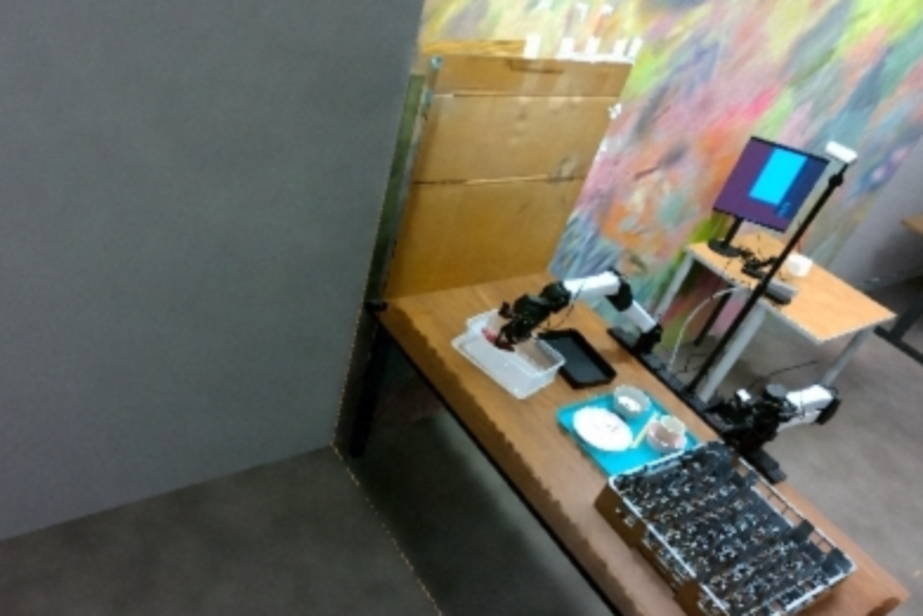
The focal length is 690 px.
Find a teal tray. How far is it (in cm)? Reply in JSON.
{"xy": [619, 459], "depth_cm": 209.8}
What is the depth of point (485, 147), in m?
2.26
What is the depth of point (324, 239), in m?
2.19
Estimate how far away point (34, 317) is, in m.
1.85
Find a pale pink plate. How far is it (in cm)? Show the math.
Location: (584, 418)
Edge pixels: (573, 416), (630, 444)
Apparent span = √((630 − 573)² + (444 − 416)²) = 64 px
Actual span ≈ 19.0 cm
Distance from the camera = focal length × actual span / apparent span = 690 × 19.0 / 64 = 204.8 cm
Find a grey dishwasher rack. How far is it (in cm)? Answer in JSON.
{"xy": [751, 506], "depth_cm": 198.7}
